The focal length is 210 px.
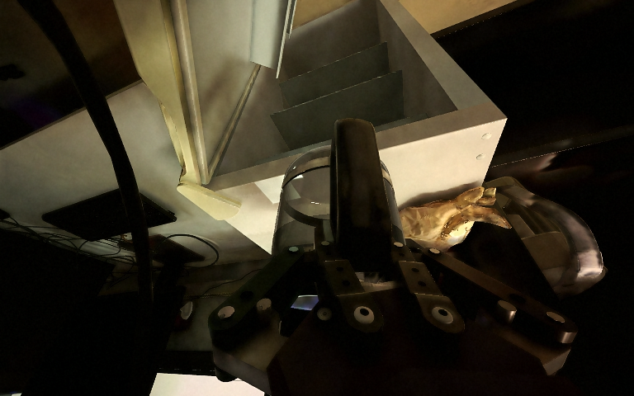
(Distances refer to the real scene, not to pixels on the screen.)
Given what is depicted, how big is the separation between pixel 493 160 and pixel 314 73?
2.059 ft

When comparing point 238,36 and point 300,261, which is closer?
point 300,261

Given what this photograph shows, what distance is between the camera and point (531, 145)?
0.762m

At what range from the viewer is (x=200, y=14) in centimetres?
24.6

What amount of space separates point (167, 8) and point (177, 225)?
717mm

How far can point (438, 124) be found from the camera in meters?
0.280

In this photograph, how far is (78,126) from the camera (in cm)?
42.6

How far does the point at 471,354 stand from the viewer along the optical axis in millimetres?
64

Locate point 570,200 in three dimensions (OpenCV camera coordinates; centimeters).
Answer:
(67.1, 0.8, 55.7)

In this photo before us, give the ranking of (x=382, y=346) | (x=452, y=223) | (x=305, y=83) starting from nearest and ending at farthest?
(x=382, y=346)
(x=452, y=223)
(x=305, y=83)

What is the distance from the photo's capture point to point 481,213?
0.316 metres

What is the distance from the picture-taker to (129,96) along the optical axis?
0.373 m

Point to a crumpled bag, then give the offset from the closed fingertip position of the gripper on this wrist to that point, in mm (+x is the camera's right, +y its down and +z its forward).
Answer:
[441, 235], offset (185, 37, 187)

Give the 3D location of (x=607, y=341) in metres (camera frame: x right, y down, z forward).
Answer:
(0.617, 0.306, 0.449)

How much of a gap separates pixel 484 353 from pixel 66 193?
946 mm

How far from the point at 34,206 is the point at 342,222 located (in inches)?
41.81

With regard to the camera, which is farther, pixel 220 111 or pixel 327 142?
pixel 327 142

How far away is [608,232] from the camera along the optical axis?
0.550 metres
